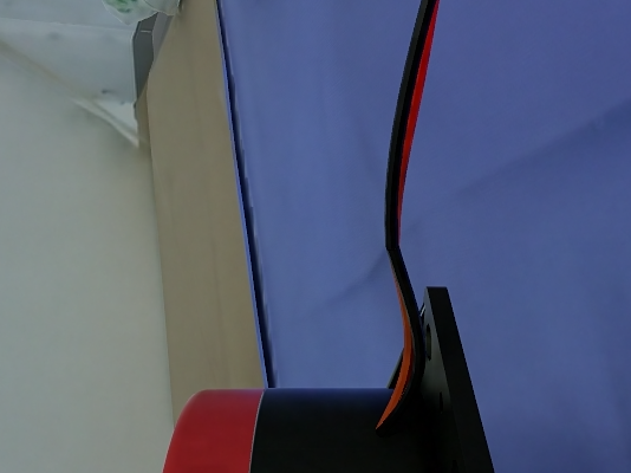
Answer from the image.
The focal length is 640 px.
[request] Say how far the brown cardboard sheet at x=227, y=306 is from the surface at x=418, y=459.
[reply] approximately 21.8 inches
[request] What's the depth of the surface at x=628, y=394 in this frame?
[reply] approximately 8.5 inches
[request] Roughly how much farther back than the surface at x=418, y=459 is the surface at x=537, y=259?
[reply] approximately 6.4 inches
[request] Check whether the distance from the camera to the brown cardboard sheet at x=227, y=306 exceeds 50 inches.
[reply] no
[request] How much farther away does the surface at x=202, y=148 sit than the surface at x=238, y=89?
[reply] approximately 3.9 inches
